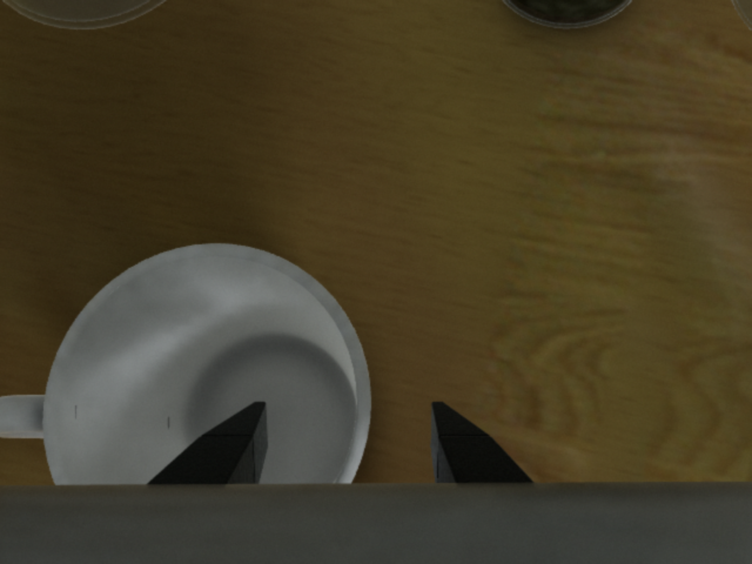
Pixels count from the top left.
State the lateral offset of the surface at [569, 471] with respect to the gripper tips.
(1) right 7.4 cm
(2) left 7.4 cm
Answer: 1
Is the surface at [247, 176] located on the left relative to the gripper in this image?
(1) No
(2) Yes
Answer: 2
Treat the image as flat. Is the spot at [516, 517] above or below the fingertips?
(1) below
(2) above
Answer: 1
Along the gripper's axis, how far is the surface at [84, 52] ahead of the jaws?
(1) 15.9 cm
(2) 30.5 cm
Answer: 1
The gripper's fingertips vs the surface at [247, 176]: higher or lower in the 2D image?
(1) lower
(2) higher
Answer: 1
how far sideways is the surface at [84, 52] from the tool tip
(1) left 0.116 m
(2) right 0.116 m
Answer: 1
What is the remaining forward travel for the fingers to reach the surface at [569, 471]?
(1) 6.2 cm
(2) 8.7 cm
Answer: 1
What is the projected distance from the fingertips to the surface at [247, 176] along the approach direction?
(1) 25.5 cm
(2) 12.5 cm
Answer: 2
